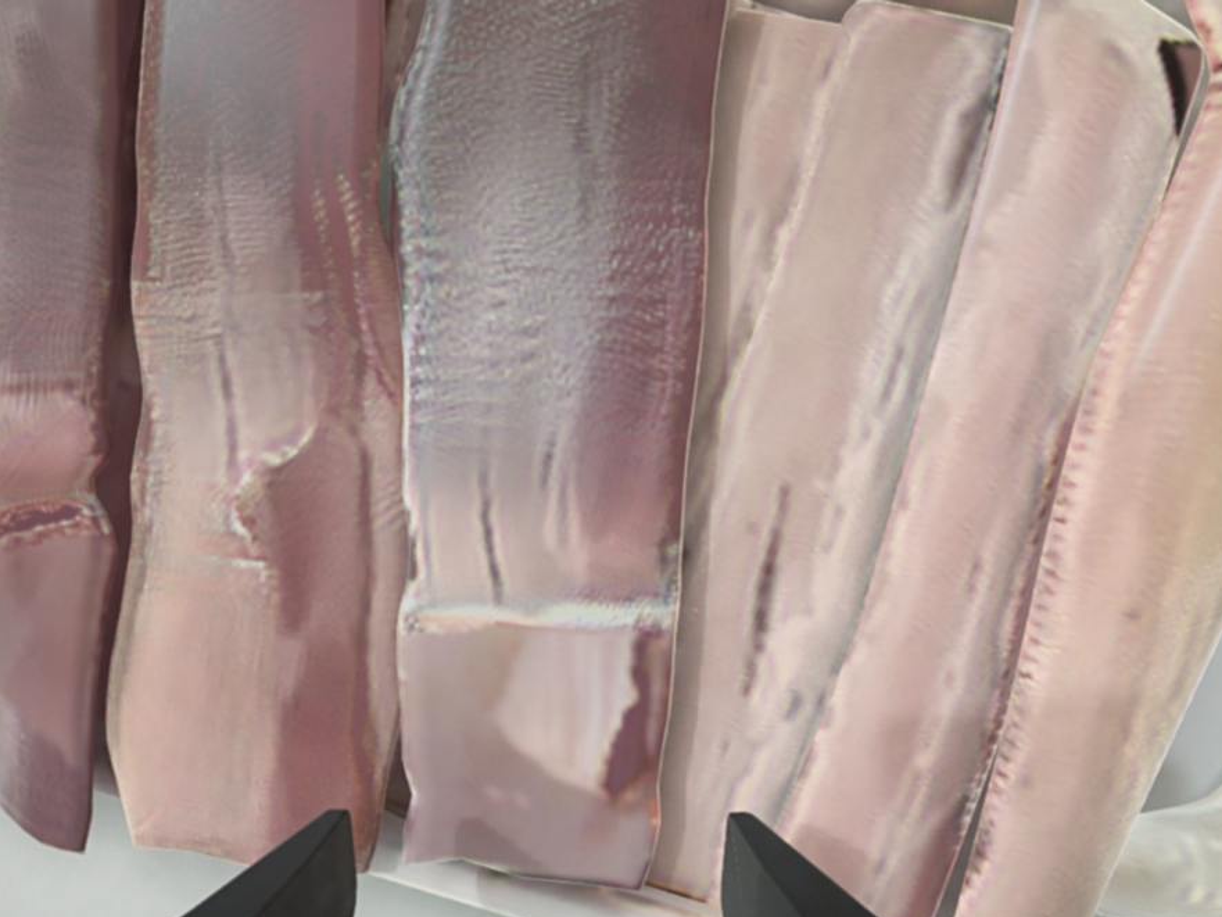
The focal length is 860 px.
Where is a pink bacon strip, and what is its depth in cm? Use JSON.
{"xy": [246, 340], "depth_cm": 12.7}
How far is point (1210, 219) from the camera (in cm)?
11.1
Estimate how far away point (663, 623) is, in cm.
13.2
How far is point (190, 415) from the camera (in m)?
0.129
